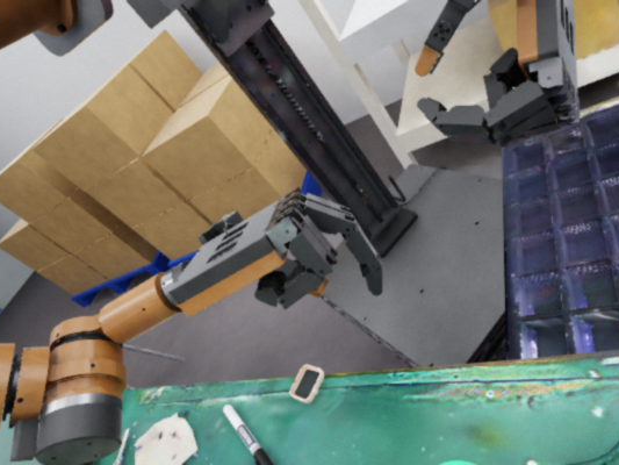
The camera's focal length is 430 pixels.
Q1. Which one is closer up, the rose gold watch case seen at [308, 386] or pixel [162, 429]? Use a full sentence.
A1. Between the rose gold watch case seen at [308, 386] and pixel [162, 429], the one that comes first in depth is the rose gold watch case seen at [308, 386].

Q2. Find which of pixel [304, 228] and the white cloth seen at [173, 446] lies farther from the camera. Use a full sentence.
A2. Between the white cloth seen at [173, 446] and pixel [304, 228], the one that lies farther from the camera is the white cloth seen at [173, 446].

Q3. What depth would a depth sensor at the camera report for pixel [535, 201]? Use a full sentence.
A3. Pixel [535, 201] lies at roughly 706 mm from the camera.

